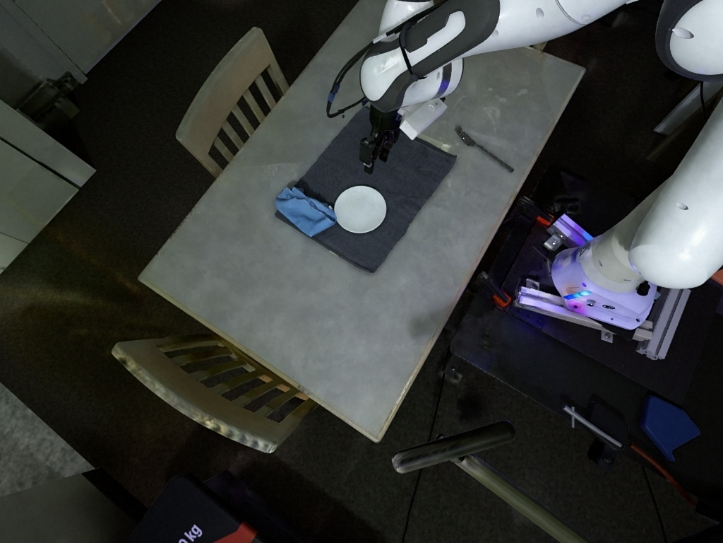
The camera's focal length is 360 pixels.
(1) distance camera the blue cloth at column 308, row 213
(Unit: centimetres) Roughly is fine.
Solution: About 96 cm.
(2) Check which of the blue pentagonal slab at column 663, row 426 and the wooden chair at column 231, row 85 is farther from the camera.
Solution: The wooden chair.
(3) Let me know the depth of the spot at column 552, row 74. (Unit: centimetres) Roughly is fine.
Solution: About 107 cm.
